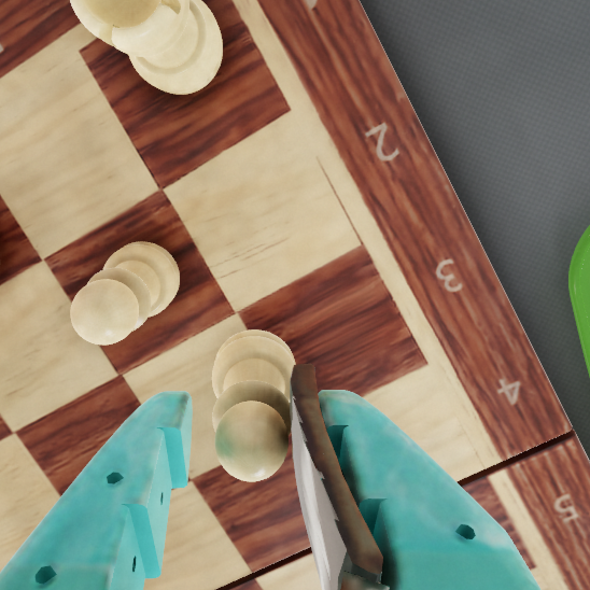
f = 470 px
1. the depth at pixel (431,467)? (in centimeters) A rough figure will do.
5 cm
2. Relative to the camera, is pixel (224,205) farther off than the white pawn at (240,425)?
Yes
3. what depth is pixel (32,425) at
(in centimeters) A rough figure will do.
11 cm
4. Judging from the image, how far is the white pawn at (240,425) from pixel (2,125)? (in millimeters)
78 mm
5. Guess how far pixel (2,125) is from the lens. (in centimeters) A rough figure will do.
9 cm
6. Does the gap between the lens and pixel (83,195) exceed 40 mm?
Yes
